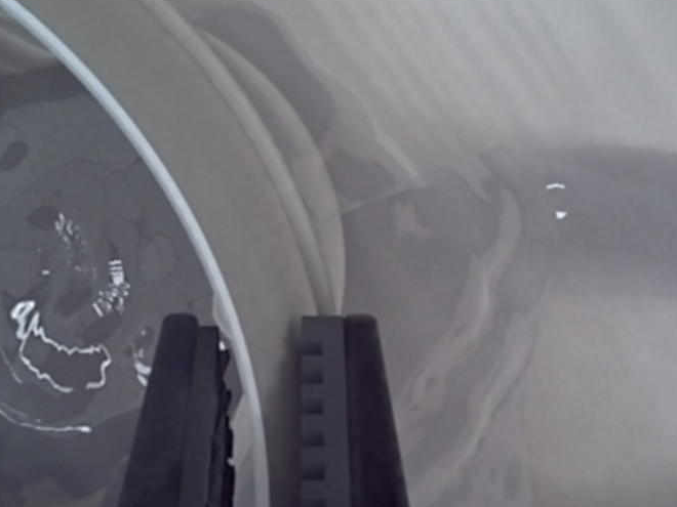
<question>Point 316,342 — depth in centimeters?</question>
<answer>11.4</answer>
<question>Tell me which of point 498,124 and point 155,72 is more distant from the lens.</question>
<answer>point 498,124</answer>
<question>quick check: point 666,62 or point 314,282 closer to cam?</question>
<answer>point 314,282</answer>
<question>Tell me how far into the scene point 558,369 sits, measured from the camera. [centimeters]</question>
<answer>27.7</answer>
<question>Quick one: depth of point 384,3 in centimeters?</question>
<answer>27.0</answer>
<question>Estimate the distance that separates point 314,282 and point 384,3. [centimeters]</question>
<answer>14.4</answer>
